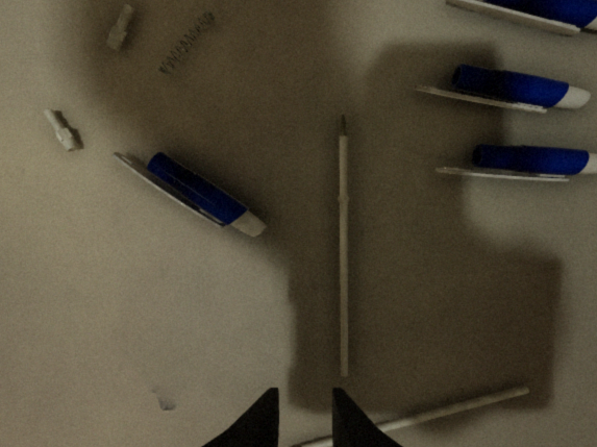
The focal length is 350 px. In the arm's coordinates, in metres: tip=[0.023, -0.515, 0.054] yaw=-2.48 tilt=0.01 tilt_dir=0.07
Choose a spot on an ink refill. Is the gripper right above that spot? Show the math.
Ink refill: at (344, 344)
Where the gripper would land: (307, 339)
Offset right in the picture ~ 0.015 m
Offset up in the picture ~ 0.000 m
Picture right, in the arm's axes = (cos(yaw), sin(yaw)) = (cos(-2.48), sin(-2.48)) = (-0.789, -0.614)
Picture up, in the arm's axes = (-sin(yaw), cos(yaw)) = (0.614, -0.789)
Move = offset right * picture right + offset up * picture up = 0.015 * (-0.789, -0.614) + 0.000 * (0.614, -0.789) = (-0.012, -0.009) m
Goal = tip + move = (0.023, -0.515) + (-0.012, -0.009) = (0.011, -0.524) m
Distance to move = sqrt((-0.012)**2 + (-0.009)**2) = 0.015 m
Lined up (within 0.02 m)? 0.015 < 0.02, so yes
